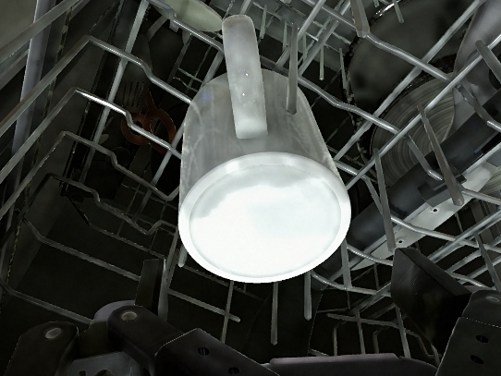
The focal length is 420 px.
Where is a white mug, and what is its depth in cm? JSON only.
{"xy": [271, 208], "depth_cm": 19.4}
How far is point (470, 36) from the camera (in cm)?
25.3
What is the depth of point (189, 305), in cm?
94.8
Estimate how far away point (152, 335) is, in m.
0.103
